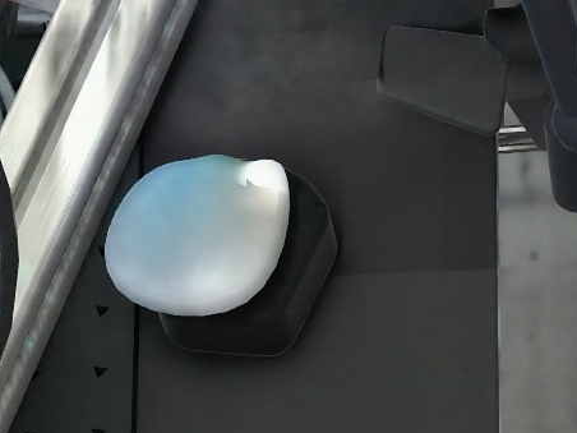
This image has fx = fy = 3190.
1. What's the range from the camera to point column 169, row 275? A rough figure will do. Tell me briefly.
I'd estimate 1.2 m.
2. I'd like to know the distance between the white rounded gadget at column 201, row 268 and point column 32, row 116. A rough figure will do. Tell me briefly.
I get 0.1 m.
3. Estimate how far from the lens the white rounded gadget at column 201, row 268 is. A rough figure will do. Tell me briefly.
The camera is 1.1 m from the white rounded gadget at column 201, row 268.
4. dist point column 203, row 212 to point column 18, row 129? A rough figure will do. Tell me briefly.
Roughly 0.1 m in a straight line.
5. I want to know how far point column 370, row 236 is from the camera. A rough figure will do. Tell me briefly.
Roughly 1.2 m.
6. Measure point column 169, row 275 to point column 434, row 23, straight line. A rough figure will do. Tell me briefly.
Straight line: 0.2 m.
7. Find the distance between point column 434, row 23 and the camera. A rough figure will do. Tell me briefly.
That's 1.3 m.
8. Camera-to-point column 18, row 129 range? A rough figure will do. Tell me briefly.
It's about 1.2 m away.
